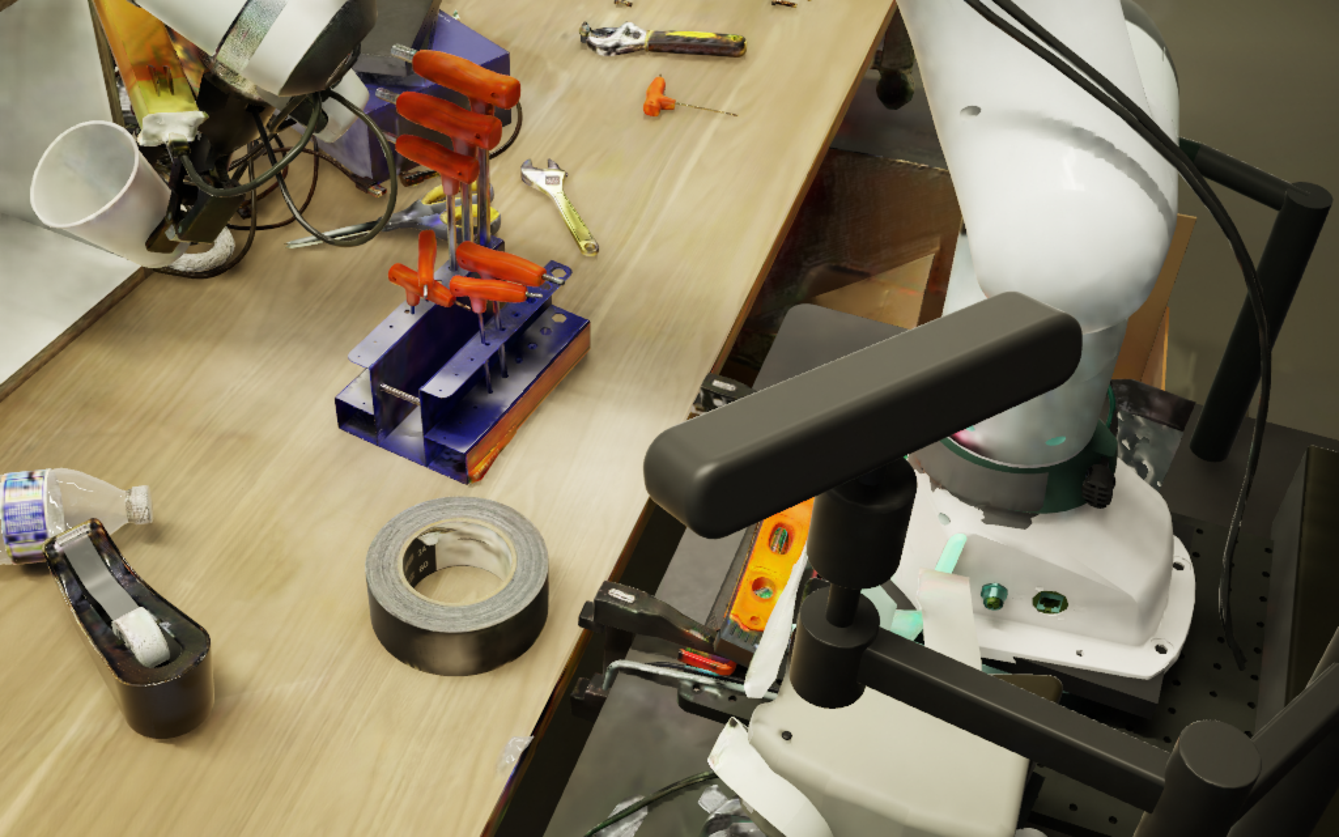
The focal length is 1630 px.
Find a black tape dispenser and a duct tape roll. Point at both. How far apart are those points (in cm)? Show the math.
Black tape dispenser: at (135, 667), depth ≈ 104.8 cm
Duct tape roll: at (493, 625), depth ≈ 110.6 cm
Difference across the image ≈ 22.5 cm
Depth difference = 110.6 - 104.8 = 5.8 cm
Distance = √(difference across the image² + depth difference²) = √(22.5² + 5.8²) = 23.2 cm
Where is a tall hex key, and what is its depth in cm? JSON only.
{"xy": [468, 166], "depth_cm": 124.2}
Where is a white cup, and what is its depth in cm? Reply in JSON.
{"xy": [101, 179], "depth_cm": 127.8}
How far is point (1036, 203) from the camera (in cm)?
81.5
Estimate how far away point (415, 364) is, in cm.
130.0
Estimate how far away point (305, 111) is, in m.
1.17
